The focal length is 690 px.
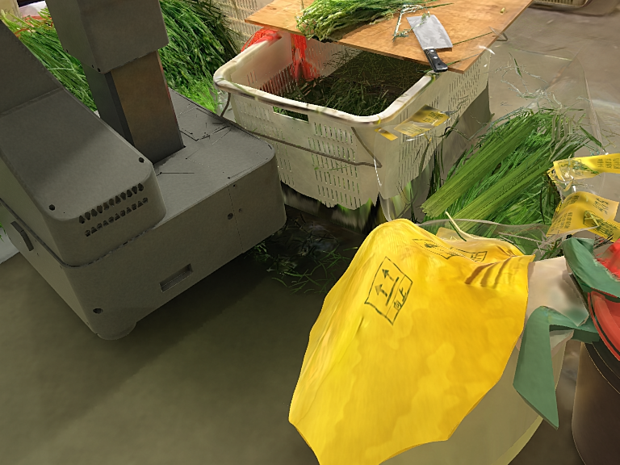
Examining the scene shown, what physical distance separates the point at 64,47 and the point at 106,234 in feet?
1.322

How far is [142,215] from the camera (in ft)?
4.196

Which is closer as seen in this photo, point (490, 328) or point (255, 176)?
point (490, 328)

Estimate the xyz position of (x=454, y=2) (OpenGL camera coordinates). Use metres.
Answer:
(0.355, 0.562, -1.683)

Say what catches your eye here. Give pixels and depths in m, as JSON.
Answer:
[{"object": "yellow sack", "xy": [465, 320], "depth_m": 0.911}, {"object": "steel cleaver", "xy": [429, 32], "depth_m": 1.566}]

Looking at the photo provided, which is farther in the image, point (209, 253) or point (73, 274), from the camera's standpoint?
point (209, 253)

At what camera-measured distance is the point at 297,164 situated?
5.217ft

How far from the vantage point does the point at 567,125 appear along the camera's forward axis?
4.611 ft

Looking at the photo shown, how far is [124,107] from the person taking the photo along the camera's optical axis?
4.475ft

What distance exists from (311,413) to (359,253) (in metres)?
0.268

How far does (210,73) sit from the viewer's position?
2.221m

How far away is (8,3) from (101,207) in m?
1.304

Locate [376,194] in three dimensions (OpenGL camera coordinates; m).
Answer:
(0.147, 0.083, -1.514)

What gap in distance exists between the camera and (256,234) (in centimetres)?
150.6

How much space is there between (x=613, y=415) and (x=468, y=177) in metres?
0.583

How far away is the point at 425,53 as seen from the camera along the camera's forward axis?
1.485m

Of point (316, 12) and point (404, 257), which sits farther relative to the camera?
point (316, 12)

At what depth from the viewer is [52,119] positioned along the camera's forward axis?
49.01 inches
